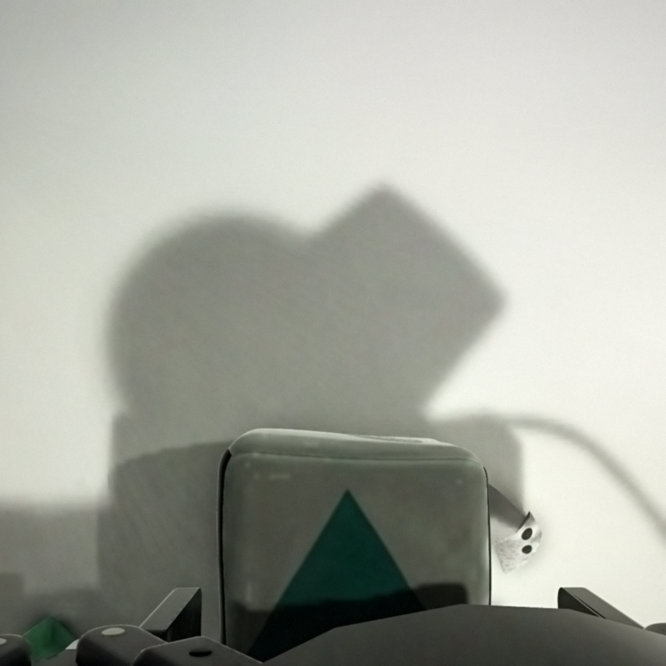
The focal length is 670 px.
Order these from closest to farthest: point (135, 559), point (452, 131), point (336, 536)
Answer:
point (336, 536) → point (135, 559) → point (452, 131)

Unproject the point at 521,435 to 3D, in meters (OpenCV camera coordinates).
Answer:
(0.078, 0.042, 0.276)

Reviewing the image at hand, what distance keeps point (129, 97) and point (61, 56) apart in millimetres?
36

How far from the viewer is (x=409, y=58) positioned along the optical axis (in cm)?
29.7

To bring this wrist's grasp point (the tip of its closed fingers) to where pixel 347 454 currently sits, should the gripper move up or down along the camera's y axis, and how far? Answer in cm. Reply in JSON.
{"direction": "up", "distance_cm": 3.7}

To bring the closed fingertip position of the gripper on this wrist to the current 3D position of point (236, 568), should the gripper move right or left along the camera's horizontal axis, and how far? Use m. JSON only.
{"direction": "left", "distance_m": 0.039}

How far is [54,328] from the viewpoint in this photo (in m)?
0.28

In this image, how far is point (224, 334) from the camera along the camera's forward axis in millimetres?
282

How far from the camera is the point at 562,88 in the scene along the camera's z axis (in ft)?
0.96

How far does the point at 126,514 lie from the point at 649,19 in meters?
0.31

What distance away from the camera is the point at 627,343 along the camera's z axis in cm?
28.0

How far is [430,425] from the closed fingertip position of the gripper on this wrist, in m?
0.11

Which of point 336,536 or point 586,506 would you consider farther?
point 586,506

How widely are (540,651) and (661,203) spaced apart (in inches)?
11.34

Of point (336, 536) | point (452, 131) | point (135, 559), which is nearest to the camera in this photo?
point (336, 536)

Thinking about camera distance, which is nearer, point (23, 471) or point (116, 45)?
point (23, 471)

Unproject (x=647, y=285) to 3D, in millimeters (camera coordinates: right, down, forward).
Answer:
(132, -20, 283)

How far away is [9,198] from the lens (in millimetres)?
290

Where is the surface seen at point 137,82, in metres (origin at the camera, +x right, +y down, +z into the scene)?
(-0.086, -0.111, 0.296)

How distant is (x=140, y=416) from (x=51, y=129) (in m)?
0.13

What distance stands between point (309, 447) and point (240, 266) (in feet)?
0.36

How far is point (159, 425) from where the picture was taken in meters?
0.28

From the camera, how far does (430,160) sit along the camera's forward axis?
0.953 ft

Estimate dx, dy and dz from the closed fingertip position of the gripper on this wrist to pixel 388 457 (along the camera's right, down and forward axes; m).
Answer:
(0.005, -0.037, 0.024)

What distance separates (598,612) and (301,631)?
0.286ft

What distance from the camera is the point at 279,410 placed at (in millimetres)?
278

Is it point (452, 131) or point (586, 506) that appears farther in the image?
point (452, 131)
